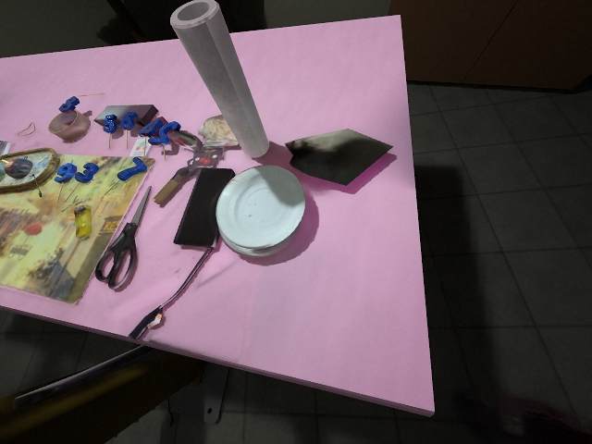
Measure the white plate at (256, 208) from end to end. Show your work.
Physical size: about 15.7 cm
Edges: (228, 239), (293, 174)
Size in the image = sqrt((293 - 228)^2 + (239 - 174)^2) = 92 px
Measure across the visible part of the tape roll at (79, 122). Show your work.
Physical size: about 8.4 cm
Edges: (58, 136), (81, 113)
Size in the image = sqrt((81 - 58)^2 + (136 - 113)^2) = 33 px
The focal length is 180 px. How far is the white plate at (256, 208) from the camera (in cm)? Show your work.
Depth = focal length * physical size / size in the image = 180 * 15.7 / 92 = 30.7 cm
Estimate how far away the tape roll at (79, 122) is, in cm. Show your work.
Depth = focal length * physical size / size in the image = 180 * 8.4 / 33 = 45.8 cm
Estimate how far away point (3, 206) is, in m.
0.441
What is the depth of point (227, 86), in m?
0.250
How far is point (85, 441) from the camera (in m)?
0.457
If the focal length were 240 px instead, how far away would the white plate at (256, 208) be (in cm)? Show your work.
Depth = focal length * physical size / size in the image = 240 * 15.7 / 92 = 41.0 cm
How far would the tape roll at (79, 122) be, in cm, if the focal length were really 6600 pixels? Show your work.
Depth = focal length * physical size / size in the image = 6600 * 8.4 / 33 = 1680.0 cm
